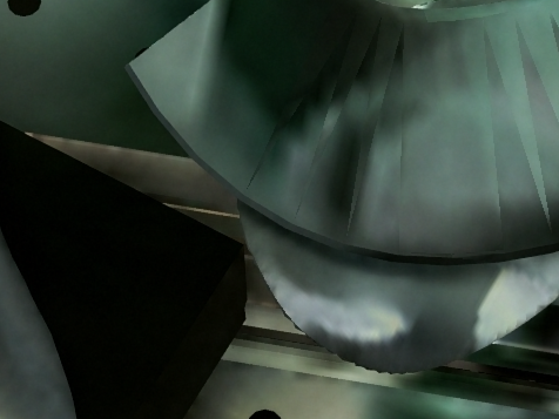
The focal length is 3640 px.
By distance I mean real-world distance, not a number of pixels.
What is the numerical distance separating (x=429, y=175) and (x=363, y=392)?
127 mm

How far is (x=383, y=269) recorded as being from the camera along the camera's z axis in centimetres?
48.9

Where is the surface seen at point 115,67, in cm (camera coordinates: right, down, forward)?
(-2.8, -2.5, 63.0)

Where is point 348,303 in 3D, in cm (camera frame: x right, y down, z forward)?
(0.9, 1.2, 48.0)

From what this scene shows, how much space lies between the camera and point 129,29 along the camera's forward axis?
63.3cm

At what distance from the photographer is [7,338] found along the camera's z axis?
0.520m

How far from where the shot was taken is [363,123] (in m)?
0.470

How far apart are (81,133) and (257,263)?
0.511ft

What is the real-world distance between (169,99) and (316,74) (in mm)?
19

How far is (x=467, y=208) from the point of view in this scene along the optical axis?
0.483m

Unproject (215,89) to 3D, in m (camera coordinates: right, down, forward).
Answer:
(-0.008, -0.015, 0.465)

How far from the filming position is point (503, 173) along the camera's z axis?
48.7 centimetres

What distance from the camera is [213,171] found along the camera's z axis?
468 millimetres

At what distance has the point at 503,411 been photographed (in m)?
0.598

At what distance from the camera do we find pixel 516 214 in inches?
19.20

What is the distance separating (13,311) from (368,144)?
0.265 feet

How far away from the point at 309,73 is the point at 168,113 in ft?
0.062
